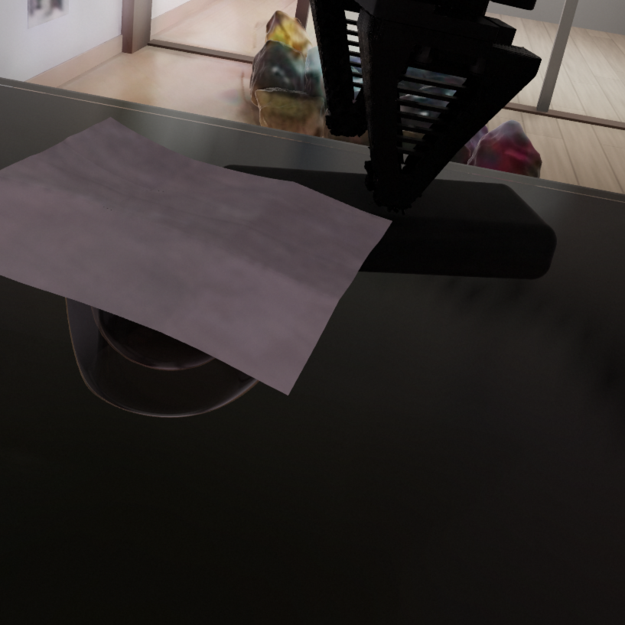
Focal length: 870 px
Give me the depth of the spot at pixel x=471, y=132. (in cm)
=> 34.0
Depth check: is the spot at pixel x=235, y=309 in front of the spot at pixel x=527, y=264 from the camera's point of view?
=> Yes
From the camera, how far is the white tissue located at x=252, y=269? (in cm)
=> 24.5
What depth does the camera see the spot at pixel x=304, y=304 at? (in cm)
=> 24.1
Give the depth of the spot at pixel x=502, y=94 relative to the camera. (in cm)
=> 32.7
Estimate the camera's range to the spot at pixel x=70, y=292. (in cm)
=> 23.2
